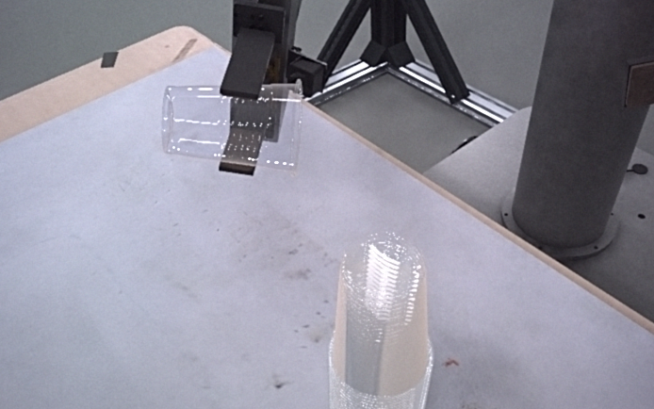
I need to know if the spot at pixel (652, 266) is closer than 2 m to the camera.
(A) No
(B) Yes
(B)
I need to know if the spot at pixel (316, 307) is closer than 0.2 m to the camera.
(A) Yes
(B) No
(B)
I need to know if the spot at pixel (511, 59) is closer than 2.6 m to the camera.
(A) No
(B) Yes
(B)
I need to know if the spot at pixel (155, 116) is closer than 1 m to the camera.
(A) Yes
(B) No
(A)
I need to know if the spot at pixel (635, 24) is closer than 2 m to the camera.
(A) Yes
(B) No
(A)
